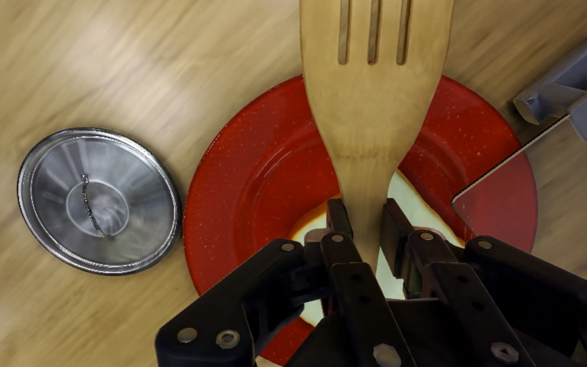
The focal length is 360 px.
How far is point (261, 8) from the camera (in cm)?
22.8
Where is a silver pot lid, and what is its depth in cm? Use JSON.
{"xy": [96, 208], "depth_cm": 27.4}
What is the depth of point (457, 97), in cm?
22.6
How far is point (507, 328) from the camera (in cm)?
8.2
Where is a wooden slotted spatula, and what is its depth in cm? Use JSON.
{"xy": [355, 112], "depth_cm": 15.0}
